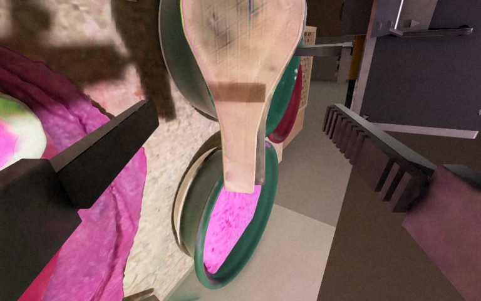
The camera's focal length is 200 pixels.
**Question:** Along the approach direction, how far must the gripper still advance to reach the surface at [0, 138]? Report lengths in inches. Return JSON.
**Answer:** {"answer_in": 2.2}

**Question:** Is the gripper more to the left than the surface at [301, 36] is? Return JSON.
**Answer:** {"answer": true}

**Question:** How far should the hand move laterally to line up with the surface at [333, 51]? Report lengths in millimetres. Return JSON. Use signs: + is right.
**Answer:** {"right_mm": 72}

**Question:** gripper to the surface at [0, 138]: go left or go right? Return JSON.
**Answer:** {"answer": "left"}

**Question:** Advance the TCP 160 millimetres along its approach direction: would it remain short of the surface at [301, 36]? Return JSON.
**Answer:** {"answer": false}

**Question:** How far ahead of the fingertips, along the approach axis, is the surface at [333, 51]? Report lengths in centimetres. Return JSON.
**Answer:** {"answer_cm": 8.1}

